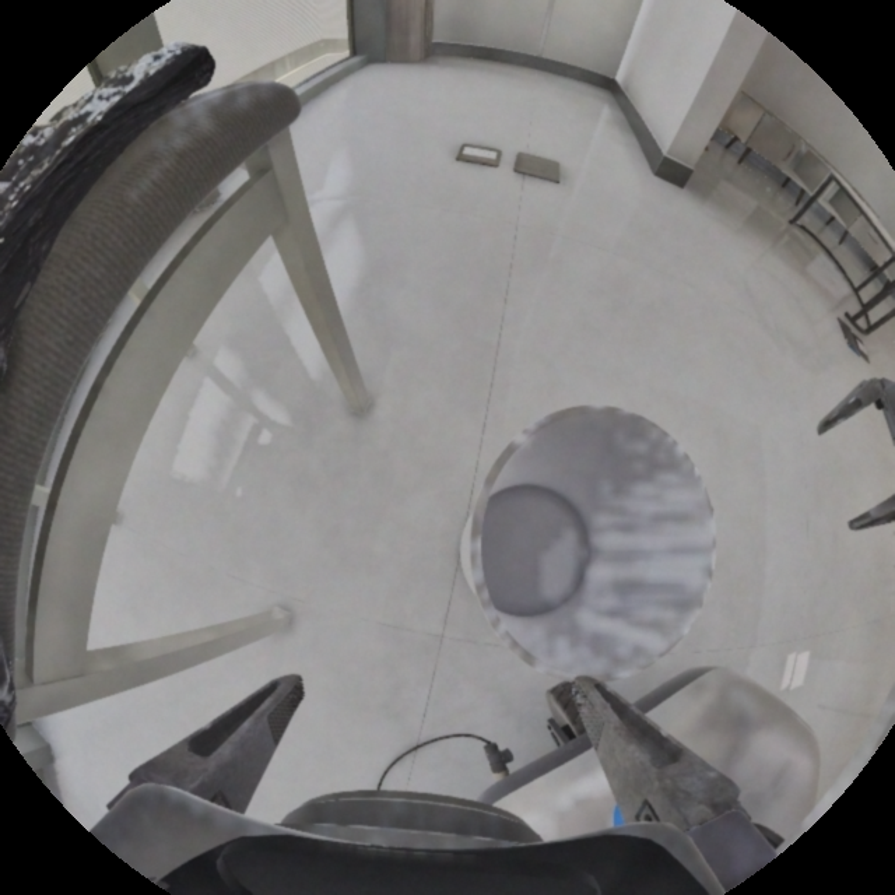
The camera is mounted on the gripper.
How far laterally do the gripper fingers have to travel to be aligned with the grey trash bin located at (585, 527)? Round it.

Looks like 20 cm right.

Is the spot at (104, 376) right of the gripper or left of it?

Looks like left.

Which way should I jog the tool to line it up with the spot at (116, 677), left or right?

Pretty sure it's left.

Which horizontal and vertical shift centers the end effector on the spot at (182, 295)? Round it.

I'd say 13 cm left and 16 cm up.

In the approach direction, what's the distance between the fingertips and the grey trash bin located at (585, 527)? Round it.

About 39 cm, forward only.

